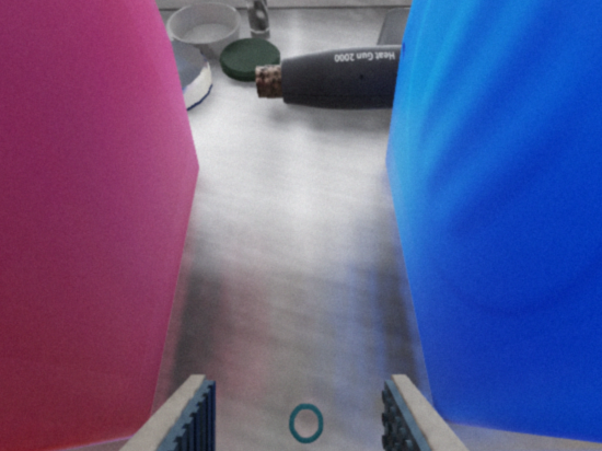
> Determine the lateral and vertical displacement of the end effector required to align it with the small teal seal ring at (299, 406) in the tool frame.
left 0.3 centimetres; down 7.3 centimetres
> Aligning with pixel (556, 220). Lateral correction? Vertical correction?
right 9.3 centimetres; up 5.3 centimetres
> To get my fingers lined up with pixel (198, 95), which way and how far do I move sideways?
left 13.4 centimetres
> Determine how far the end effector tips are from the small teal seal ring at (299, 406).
approx. 15.1 centimetres
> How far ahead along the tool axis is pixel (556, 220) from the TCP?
approx. 2.7 centimetres
